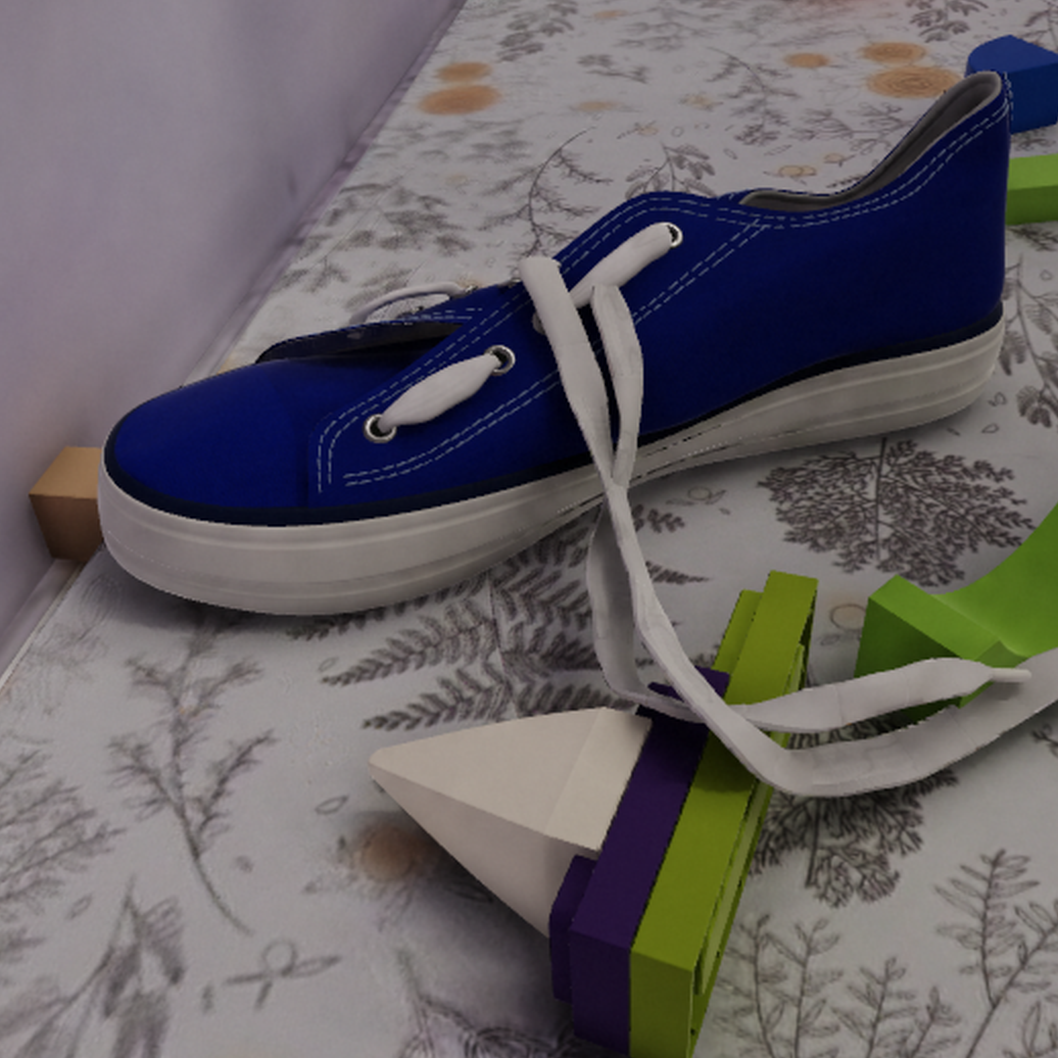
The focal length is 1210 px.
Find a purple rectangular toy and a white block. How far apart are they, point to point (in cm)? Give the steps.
Purple rectangular toy: pixel (599, 991), depth: about 19.7 cm
White block: pixel (579, 785), depth: about 21.3 cm
Offset across the image: about 3.1 cm
Depth offset = 21.3 - 19.7 = 1.6 cm
Total distance = sqrt(offset across the image^2 + depth offset^2) = sqrt(3.1^2 + 1.6^2) = 3.5 cm
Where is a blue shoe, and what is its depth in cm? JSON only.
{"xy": [317, 497], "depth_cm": 28.7}
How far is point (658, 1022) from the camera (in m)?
0.195
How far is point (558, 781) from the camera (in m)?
0.215
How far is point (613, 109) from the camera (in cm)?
54.9
